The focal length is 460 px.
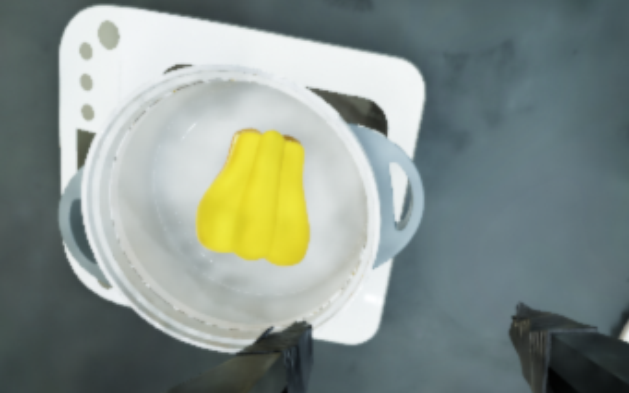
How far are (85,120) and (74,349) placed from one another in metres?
0.158

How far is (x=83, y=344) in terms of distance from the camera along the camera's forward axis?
1.045ft

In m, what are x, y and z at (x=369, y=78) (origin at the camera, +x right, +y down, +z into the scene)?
(0.028, -0.055, 0.221)

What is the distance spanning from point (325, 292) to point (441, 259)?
0.090m

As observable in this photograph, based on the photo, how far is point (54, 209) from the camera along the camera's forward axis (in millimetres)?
300

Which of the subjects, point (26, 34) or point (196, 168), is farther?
point (26, 34)

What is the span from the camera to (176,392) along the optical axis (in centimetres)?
9.4

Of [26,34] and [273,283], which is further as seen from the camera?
[26,34]

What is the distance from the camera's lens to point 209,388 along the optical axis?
0.309 ft

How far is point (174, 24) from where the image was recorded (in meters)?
0.230

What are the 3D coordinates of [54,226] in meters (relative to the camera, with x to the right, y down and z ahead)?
(-0.152, 0.019, 0.302)

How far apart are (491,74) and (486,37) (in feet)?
0.063

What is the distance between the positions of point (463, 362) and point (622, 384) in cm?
22.5

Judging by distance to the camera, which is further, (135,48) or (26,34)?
(26,34)

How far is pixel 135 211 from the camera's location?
8.73 inches

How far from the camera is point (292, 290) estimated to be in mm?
240

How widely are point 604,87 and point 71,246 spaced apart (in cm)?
27.1

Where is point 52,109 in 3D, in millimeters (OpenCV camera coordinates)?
(-142, -47, 286)

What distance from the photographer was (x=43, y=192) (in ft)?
0.979

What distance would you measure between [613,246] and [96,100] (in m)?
0.292

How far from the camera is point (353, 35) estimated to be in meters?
0.251
